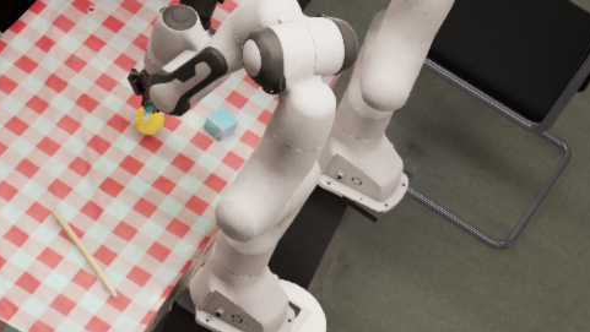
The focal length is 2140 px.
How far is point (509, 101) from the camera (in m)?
5.344
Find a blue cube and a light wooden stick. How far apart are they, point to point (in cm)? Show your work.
Blue cube: at (218, 119), depth: about 459.8 cm
Light wooden stick: at (61, 224), depth: about 433.3 cm
Offset in the image plane: about 38.7 cm
Depth offset = 459.8 - 433.3 = 26.5 cm
Total distance = sqrt(offset in the image plane^2 + depth offset^2) = sqrt(38.7^2 + 26.5^2) = 46.9 cm
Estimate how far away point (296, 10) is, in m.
3.930
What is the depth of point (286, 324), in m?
4.324
